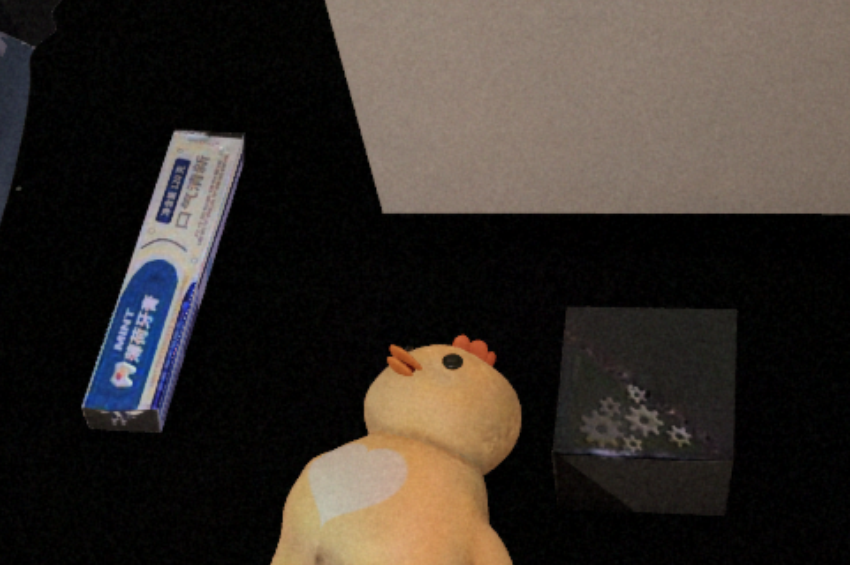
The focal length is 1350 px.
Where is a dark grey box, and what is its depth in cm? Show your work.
Pixel: (637, 414)
Edges: (641, 511), (646, 307)
Size in the image = √((646 − 641)² + (511 − 307)²) = 204 px
True size ≈ 12.9 cm
Distance from the camera = focal length × true size ÷ size in the image = 1350 × 12.9 ÷ 204 = 85.4 cm
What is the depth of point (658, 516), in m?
0.850
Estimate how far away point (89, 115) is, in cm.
111.4
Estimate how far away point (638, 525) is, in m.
0.848
